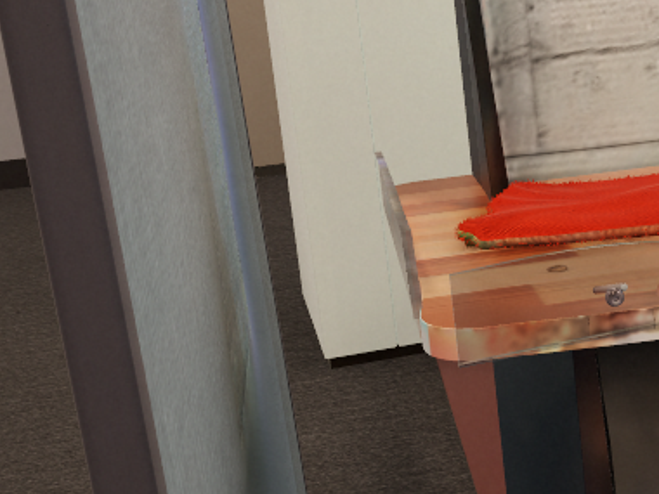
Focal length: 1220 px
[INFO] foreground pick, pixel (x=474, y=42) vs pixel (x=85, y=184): pixel (x=85, y=184)
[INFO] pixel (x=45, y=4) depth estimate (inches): 10.1
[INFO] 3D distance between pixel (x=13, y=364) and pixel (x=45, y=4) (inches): 84.1
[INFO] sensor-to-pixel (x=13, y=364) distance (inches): 91.3
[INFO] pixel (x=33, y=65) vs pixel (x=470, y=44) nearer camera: pixel (x=33, y=65)
